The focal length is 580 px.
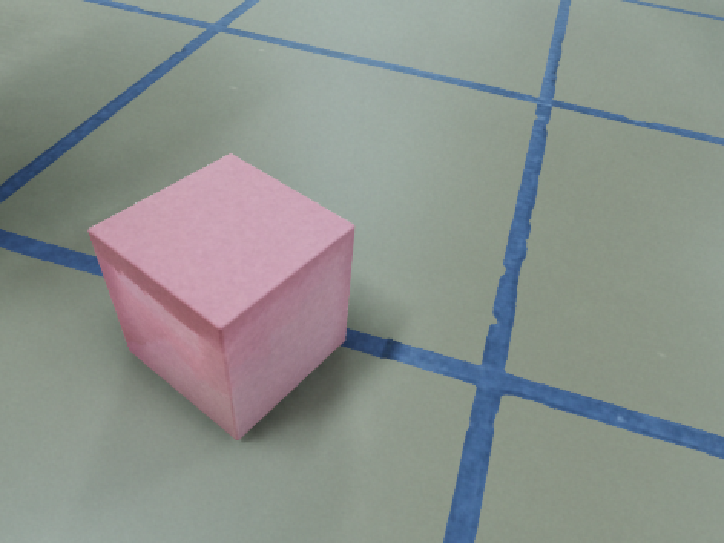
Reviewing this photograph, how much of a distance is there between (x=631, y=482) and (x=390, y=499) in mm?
85

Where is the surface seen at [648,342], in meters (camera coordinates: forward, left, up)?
(0.244, -0.122, -0.030)

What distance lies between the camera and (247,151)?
320 mm

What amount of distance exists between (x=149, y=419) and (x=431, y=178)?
0.618ft

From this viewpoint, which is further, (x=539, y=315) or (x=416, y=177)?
(x=416, y=177)

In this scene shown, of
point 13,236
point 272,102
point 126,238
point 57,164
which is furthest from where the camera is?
point 272,102

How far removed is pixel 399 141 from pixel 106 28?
233 mm

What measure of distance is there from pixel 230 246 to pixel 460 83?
272 millimetres

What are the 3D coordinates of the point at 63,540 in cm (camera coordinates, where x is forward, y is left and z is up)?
(17.3, 8.8, -7.9)

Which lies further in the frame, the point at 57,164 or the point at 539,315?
the point at 57,164

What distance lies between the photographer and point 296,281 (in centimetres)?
17.6

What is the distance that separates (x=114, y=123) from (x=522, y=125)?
0.242 metres

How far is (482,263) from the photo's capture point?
271 millimetres

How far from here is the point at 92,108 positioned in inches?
13.32

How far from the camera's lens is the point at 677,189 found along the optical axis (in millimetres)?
326

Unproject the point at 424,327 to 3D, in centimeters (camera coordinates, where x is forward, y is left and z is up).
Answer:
(24.1, -2.6, -2.3)

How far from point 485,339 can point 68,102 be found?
274 millimetres

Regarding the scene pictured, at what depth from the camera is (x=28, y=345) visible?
22.1cm

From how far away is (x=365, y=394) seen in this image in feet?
0.707

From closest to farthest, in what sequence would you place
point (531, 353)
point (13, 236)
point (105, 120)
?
point (531, 353), point (13, 236), point (105, 120)

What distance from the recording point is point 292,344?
0.639 feet

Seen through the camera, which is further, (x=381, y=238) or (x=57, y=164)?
(x=57, y=164)

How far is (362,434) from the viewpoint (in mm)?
204
